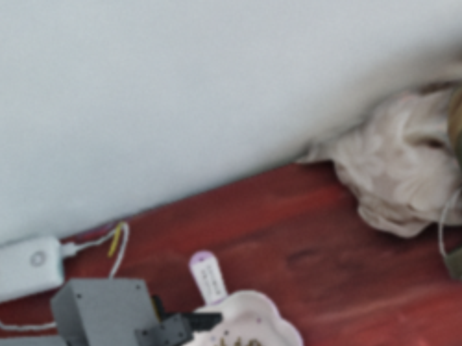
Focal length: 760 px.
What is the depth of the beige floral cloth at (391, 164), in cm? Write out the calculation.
True size ≈ 16.1 cm
Opposite edges: (378, 106), (407, 236)
Apparent size = √((407 − 378)² + (236 − 106)²) = 133 px
Depth = focal length × true size / apparent size = 760 × 16.1 / 133 = 92.0 cm
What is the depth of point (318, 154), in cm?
96.4
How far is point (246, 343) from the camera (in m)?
0.902
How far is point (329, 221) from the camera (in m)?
0.945
